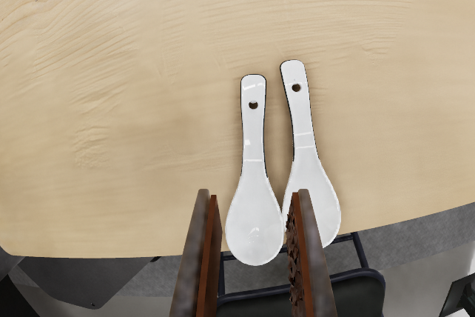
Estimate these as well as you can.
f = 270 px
To line the gripper up with the white soup spoon at 248,245, it needs to move 0.4 centimeters to the left.
Lining my fingers up with the spot at pixel 294,78 takes a sideways move of 2.6 centimeters to the right.
The left/right gap between the gripper fingers and the spot at pixel 260,210 measures 0.5 centimeters to the right.
Measured along the approach axis, the fingertips are short of the white soup spoon at 248,245 by 4.2 centimeters.
